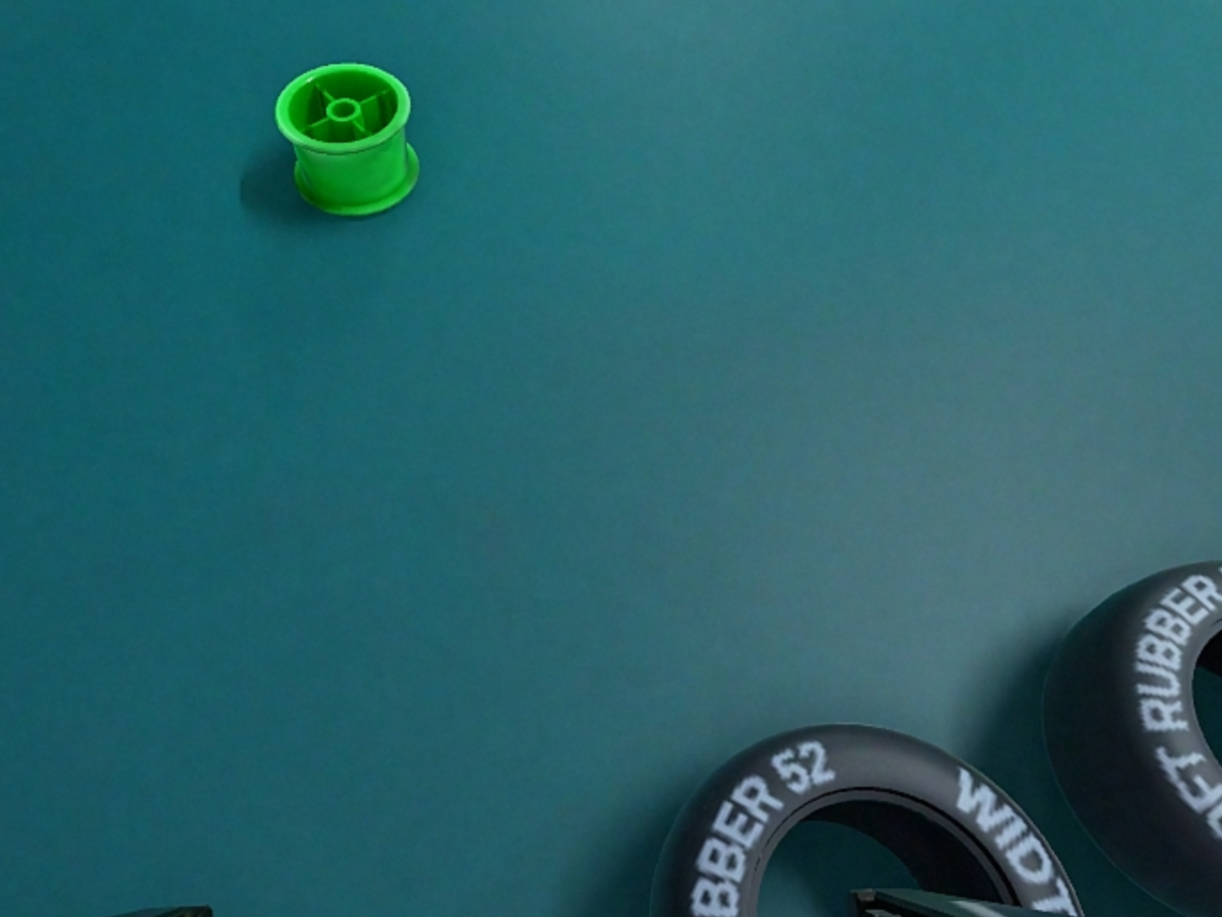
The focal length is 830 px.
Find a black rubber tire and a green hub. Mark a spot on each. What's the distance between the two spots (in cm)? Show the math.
Black rubber tire: at (939, 809), depth ≈ 9.9 cm
Green hub: at (345, 150), depth ≈ 15.8 cm
Gap across the image ≈ 13.4 cm
Depth gap = 15.8 − 9.9 = 5.9 cm
Distance = √(gap across the image² + depth gap²) = √(13.4² + 5.9²) = 14.6 cm
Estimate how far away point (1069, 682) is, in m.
0.117
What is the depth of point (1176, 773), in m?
0.102
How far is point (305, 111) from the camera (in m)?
0.171
